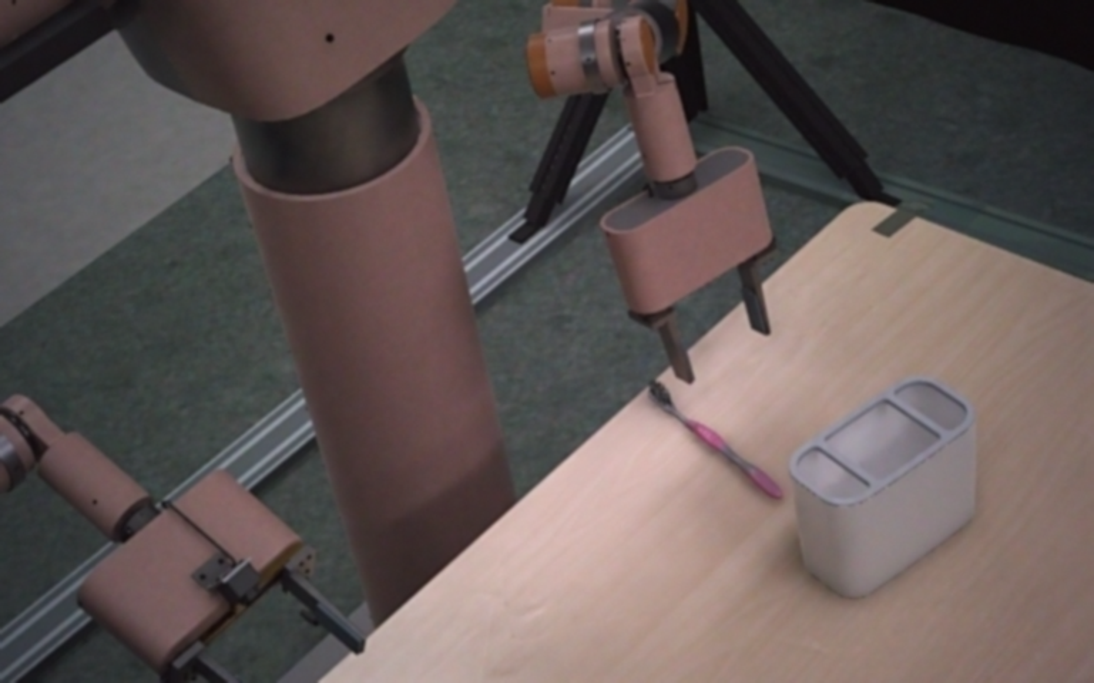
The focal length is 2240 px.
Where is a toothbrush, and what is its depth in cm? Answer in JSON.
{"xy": [778, 494], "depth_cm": 186.6}
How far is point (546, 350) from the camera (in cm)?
297.4
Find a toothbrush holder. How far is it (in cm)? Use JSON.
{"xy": [906, 433], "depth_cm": 183.0}
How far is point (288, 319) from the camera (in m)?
2.027
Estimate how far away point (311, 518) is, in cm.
280.0
